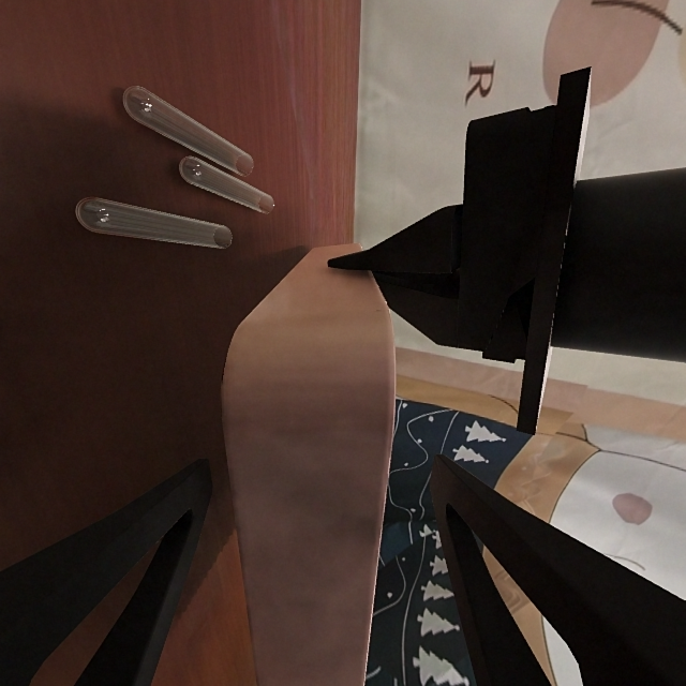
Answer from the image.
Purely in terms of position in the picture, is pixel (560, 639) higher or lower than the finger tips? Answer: lower
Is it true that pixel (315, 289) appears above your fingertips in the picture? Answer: yes
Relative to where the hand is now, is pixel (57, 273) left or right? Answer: left
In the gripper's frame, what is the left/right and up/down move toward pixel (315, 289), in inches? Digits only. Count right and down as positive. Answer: (0, -2)
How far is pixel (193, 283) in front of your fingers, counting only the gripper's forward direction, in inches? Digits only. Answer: 3
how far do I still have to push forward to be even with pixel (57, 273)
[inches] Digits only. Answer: 1
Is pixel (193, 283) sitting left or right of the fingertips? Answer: left
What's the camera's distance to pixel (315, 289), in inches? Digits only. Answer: 5
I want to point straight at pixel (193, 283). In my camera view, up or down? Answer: up
